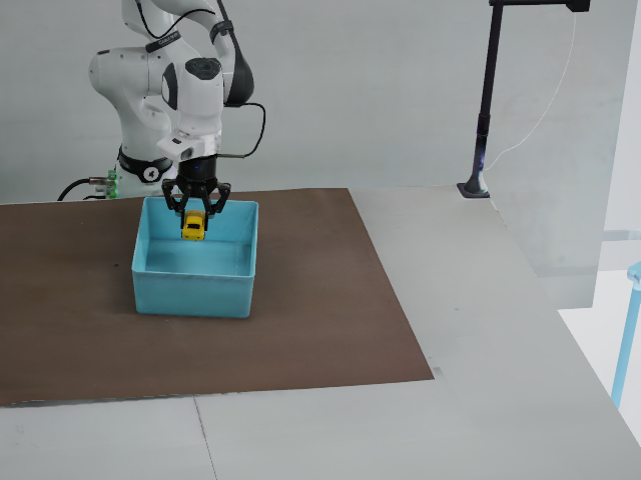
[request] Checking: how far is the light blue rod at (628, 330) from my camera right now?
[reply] 4.61 m.
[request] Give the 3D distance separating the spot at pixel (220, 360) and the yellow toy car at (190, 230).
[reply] 0.32 m.
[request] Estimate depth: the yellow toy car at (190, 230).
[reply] 3.64 m.
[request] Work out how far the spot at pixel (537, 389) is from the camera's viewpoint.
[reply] 3.42 m.
